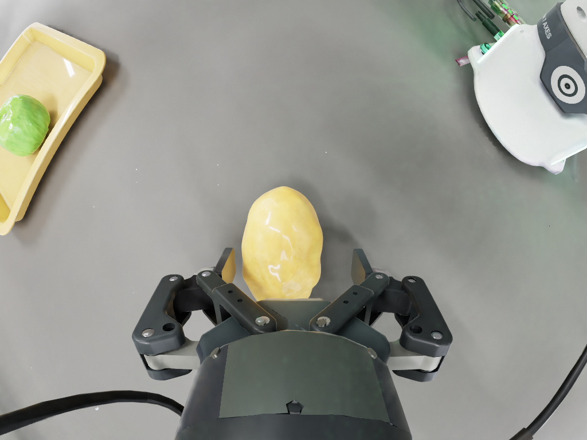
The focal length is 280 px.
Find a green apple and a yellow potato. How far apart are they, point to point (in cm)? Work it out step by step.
Green apple: at (19, 110), depth: about 19.5 cm
Yellow potato: at (276, 264), depth: about 17.8 cm
Difference across the image: about 34.3 cm
Depth difference = 19.5 - 17.8 = 1.7 cm
Total distance = sqrt(difference across the image^2 + depth difference^2) = sqrt(34.3^2 + 1.7^2) = 34.3 cm
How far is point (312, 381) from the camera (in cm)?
6.0
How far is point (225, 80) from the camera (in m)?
0.27
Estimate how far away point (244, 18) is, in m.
0.28
